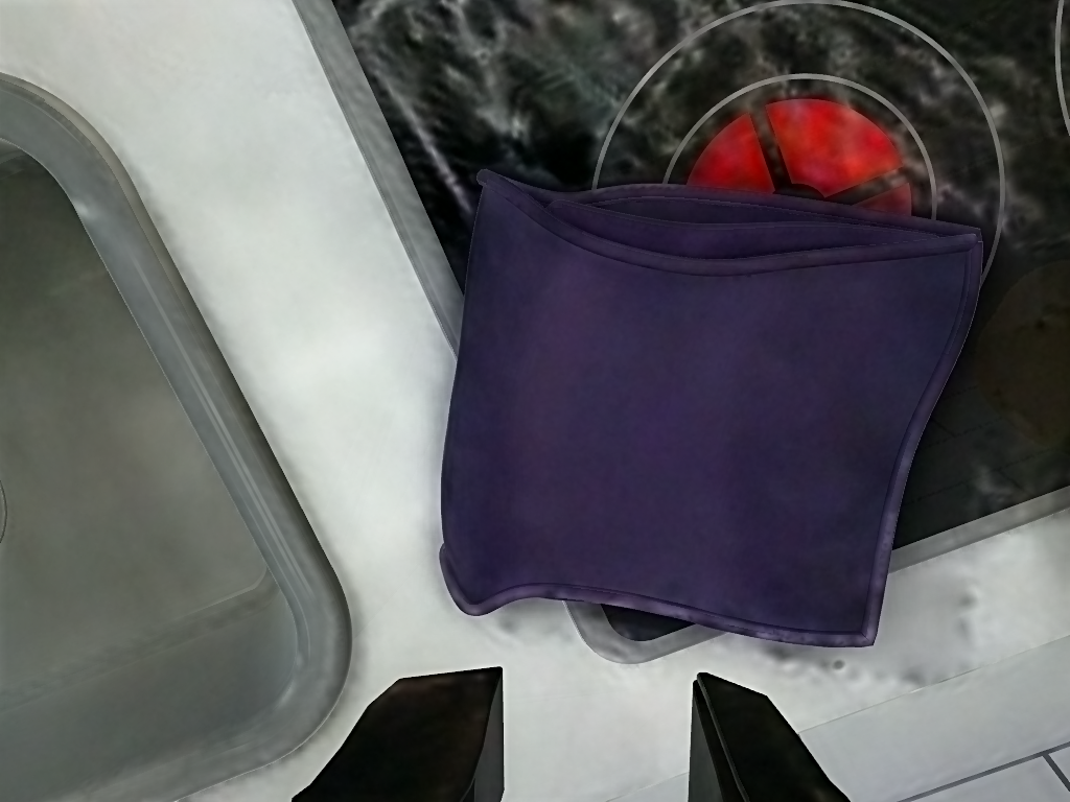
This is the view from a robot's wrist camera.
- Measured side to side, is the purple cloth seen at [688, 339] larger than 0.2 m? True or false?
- false
